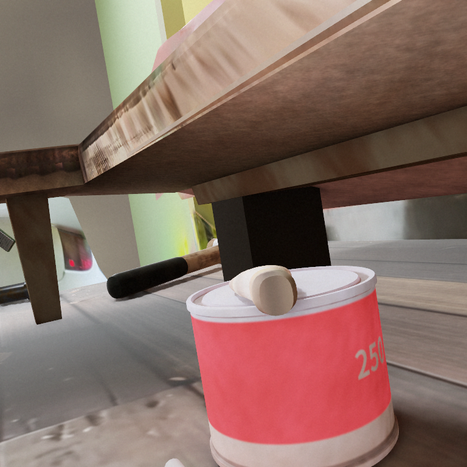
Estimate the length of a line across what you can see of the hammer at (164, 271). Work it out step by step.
Real size ≈ 3.1 cm
Edges: (161, 261), (168, 281)
Size in pixels = sqrt((168 - 161)^2 + (281 - 261)^2) = 21 px
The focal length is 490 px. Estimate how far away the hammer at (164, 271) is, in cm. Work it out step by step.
Depth = focal length * real size / size in pixels = 490 * 3.1 / 21 = 72.3 cm
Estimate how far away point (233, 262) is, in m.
0.558
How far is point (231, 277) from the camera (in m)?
0.569
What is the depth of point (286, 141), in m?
0.344
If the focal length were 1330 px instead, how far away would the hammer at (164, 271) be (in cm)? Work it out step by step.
Depth = focal length * real size / size in pixels = 1330 * 3.1 / 21 = 196.3 cm
